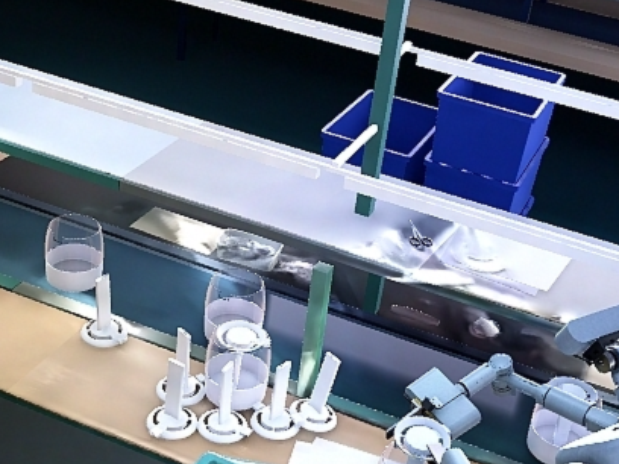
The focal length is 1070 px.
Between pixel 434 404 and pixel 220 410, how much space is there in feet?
1.667

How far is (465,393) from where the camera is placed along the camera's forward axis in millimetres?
2309

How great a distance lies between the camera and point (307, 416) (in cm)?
254.3

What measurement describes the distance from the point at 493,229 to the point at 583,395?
0.561 metres

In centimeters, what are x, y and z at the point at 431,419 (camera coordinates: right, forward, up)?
(25.7, 223.3, -39.4)

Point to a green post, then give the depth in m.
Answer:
[319, 275], 2.446 m

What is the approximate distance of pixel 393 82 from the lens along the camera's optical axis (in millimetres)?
2472

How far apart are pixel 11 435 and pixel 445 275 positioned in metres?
1.758

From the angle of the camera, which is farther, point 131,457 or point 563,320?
point 131,457

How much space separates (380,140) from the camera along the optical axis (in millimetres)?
2523

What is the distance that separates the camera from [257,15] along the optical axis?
2.691 metres

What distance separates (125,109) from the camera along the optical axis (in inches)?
97.12

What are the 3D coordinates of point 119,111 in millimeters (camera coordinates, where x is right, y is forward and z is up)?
(-436, 2471, 276)

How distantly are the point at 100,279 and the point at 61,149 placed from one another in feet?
1.159

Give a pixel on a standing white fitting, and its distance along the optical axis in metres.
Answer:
[273, 419], 2.527 metres

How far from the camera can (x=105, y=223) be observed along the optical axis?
128.51 inches

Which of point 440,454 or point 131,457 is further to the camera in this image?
point 131,457

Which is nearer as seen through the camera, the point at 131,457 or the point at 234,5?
the point at 234,5

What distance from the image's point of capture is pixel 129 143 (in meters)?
2.821
